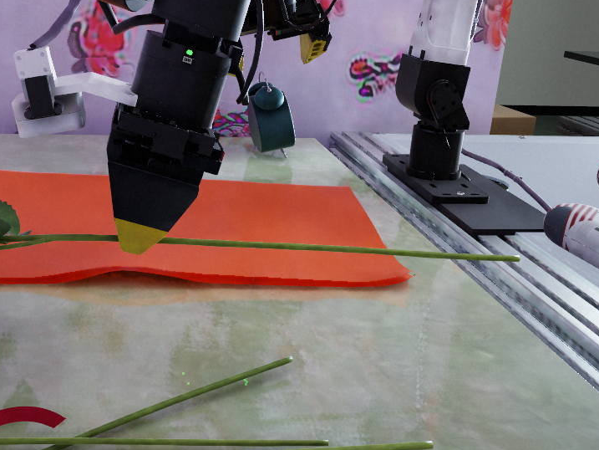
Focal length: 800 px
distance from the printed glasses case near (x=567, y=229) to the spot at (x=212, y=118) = 44.4cm
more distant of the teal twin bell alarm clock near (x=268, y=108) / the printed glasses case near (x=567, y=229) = the teal twin bell alarm clock
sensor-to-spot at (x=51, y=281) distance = 65.4cm
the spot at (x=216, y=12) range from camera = 48.5cm
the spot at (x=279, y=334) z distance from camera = 60.2cm
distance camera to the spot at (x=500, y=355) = 60.2cm
